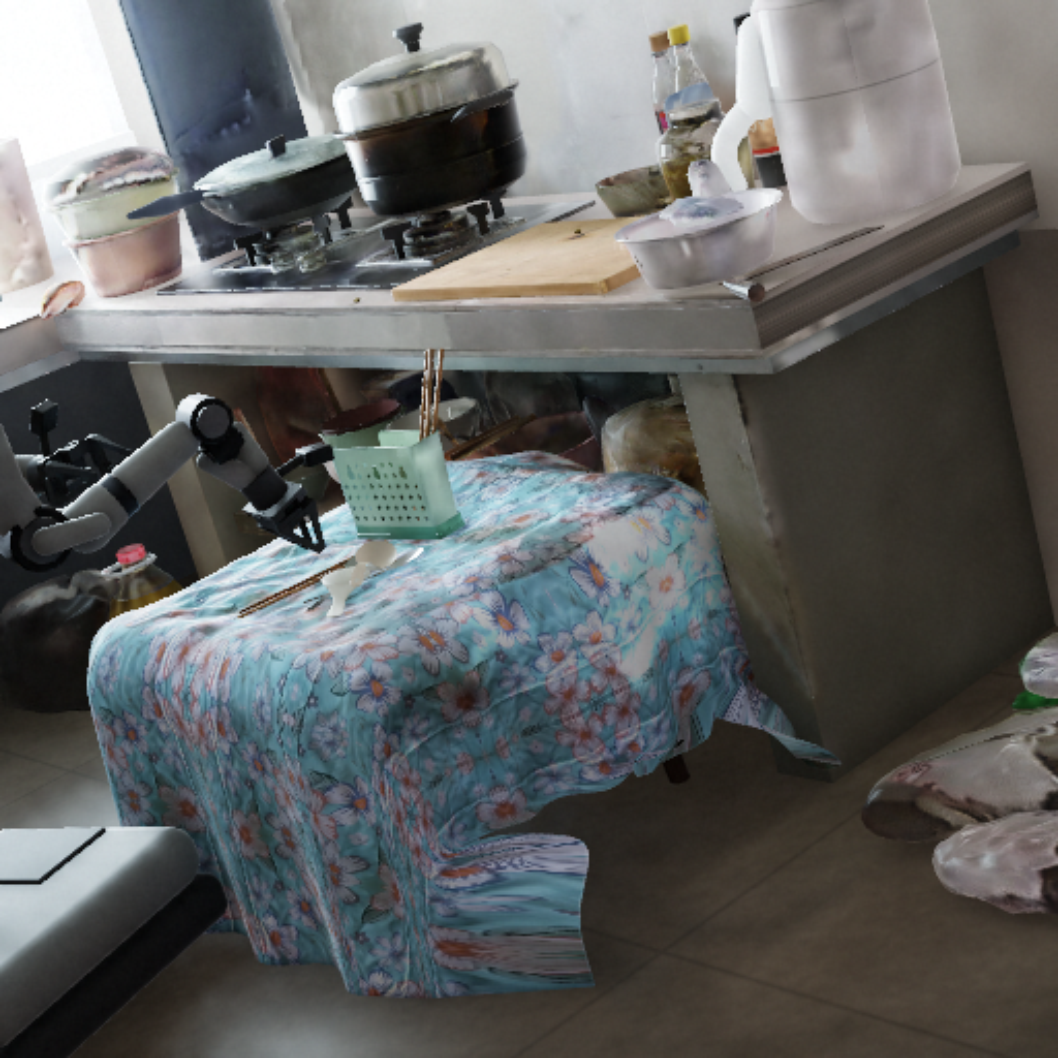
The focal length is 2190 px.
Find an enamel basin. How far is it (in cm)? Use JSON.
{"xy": [682, 253], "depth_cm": 284.4}
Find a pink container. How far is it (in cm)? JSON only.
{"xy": [110, 253], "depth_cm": 399.4}
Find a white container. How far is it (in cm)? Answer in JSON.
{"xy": [885, 125], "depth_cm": 292.4}
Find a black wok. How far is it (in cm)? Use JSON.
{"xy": [304, 164], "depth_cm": 379.0}
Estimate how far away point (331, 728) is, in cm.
276.6
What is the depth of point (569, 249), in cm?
323.7
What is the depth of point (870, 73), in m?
2.90
